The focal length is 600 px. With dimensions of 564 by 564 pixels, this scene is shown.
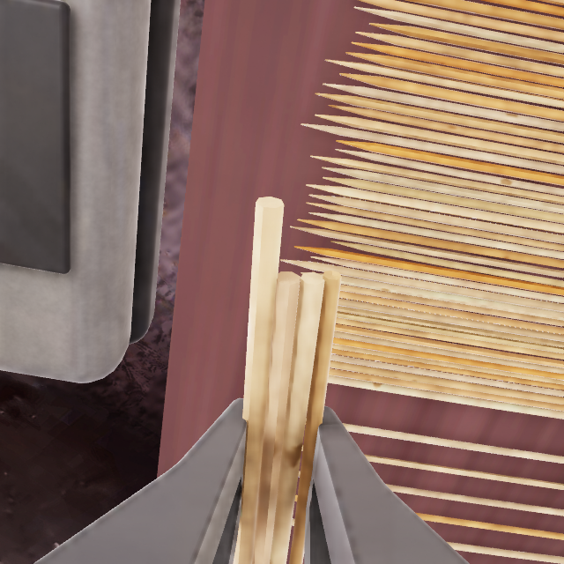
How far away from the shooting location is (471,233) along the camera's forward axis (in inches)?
10.28

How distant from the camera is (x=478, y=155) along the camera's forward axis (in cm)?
24.3

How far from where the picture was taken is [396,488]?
1.136 feet

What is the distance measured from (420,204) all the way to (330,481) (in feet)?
0.621

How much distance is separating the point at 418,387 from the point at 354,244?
0.089 meters

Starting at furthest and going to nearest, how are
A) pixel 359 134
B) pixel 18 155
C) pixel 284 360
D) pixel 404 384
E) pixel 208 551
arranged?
pixel 18 155 → pixel 404 384 → pixel 359 134 → pixel 284 360 → pixel 208 551

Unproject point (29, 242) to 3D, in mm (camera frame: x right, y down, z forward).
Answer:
(-193, -30, 455)

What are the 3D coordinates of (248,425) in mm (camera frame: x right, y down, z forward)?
(-6, 25, 102)

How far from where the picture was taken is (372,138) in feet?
0.791

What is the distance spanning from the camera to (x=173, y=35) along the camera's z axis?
0.486 meters

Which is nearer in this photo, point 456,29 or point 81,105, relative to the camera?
point 456,29

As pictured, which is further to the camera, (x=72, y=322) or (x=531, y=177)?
(x=72, y=322)

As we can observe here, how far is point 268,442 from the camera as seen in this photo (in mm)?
105

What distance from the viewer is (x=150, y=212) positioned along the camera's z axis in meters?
0.550

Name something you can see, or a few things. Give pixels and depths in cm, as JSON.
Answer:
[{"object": "bamboo stick", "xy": [470, 284], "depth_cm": 27.4}]

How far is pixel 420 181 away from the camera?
0.251m

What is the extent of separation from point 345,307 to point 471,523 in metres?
0.174
